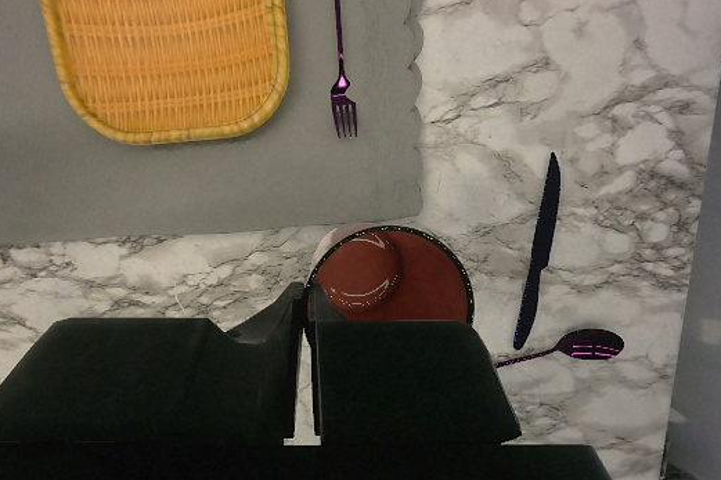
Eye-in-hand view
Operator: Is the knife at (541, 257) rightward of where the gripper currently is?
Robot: Yep
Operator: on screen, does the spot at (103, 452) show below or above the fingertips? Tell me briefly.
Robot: The spot at (103, 452) appears below the fingertips in the picture.
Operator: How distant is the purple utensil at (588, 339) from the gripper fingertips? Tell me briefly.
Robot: Around 35.6 cm, I'd say.
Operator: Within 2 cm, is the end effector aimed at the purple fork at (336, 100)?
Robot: Nope
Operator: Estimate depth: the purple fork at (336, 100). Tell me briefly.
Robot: Somewhere near 25.3 cm.
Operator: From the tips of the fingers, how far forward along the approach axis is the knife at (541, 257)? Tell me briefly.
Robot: The knife at (541, 257): 9.9 cm.
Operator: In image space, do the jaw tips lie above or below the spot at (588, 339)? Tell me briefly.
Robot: The jaw tips appear above the spot at (588, 339) in the image.
